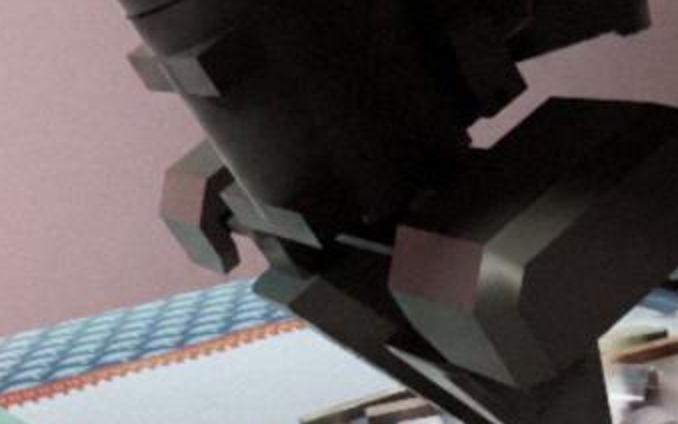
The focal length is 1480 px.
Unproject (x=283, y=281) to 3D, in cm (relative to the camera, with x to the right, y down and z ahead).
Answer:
(-1.5, 1.8, 39.4)

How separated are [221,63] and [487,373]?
3.38 inches

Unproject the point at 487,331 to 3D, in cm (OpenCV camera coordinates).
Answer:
(2.7, 2.2, 27.0)

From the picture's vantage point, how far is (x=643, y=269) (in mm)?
278

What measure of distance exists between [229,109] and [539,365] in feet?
0.312

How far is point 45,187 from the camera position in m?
2.259

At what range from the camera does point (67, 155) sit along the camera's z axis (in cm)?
226.9

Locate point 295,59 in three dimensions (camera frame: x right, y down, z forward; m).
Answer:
(-0.009, -0.032, 0.316)

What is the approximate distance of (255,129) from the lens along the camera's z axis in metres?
0.325

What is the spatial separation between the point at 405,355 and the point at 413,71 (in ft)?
0.205

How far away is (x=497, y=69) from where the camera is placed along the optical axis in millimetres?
335

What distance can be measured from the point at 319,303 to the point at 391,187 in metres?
0.064

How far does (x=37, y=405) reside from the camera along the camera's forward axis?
817mm

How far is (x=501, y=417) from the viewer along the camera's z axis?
33.7 centimetres

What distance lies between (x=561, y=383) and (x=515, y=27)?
83mm

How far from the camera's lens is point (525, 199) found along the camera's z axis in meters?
0.276

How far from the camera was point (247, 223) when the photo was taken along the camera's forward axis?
1.192 feet
